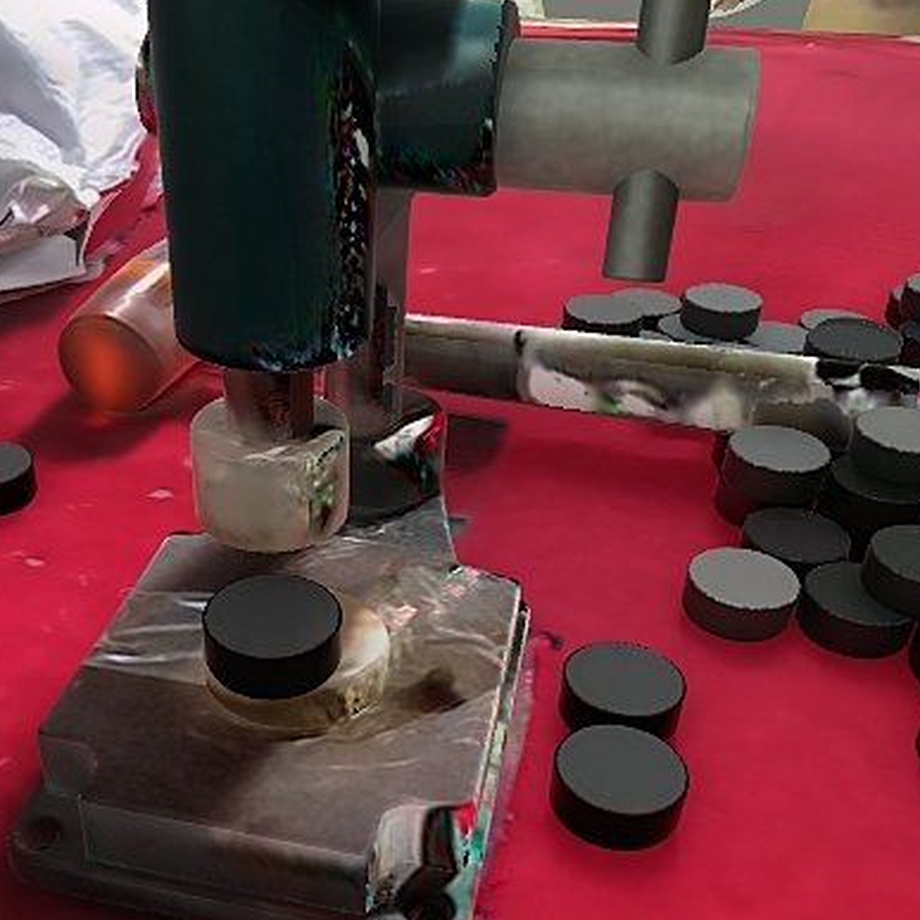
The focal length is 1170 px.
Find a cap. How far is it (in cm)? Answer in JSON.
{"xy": [792, 528], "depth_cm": 39.8}
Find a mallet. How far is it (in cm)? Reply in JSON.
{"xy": [505, 355], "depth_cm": 45.7}
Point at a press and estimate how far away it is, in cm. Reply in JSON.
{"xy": [307, 67], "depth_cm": 21.2}
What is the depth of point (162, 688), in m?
0.306
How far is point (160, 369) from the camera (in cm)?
48.2
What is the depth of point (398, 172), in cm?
23.9
